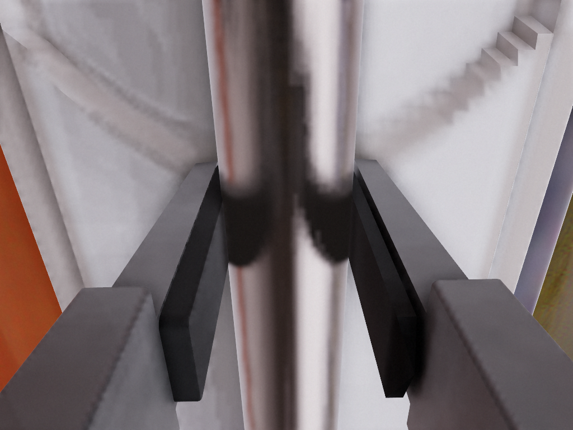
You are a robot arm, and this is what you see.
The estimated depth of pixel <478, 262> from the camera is 9 cm.
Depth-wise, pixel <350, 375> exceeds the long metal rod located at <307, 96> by 6 cm.
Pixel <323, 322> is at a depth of 7 cm.
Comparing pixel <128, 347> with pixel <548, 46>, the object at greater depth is pixel <548, 46>.
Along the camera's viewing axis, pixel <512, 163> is 8 cm out.
